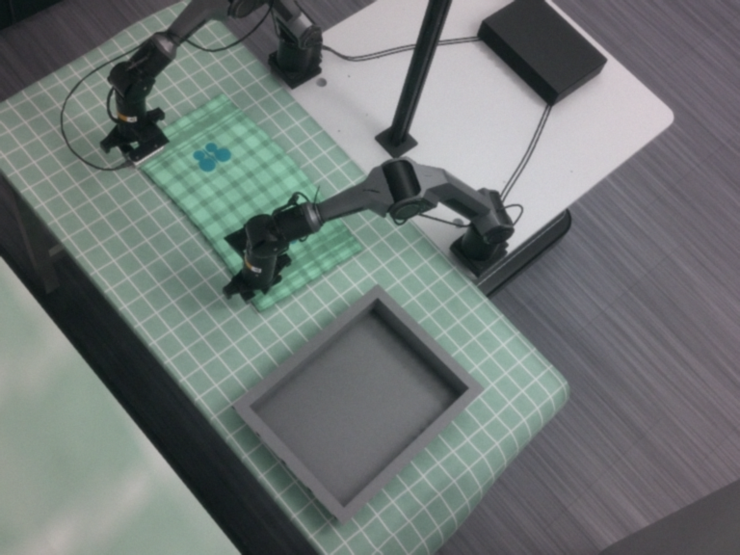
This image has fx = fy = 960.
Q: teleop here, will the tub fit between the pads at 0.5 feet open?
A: no
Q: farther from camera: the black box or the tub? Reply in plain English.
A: I'd go with the black box.
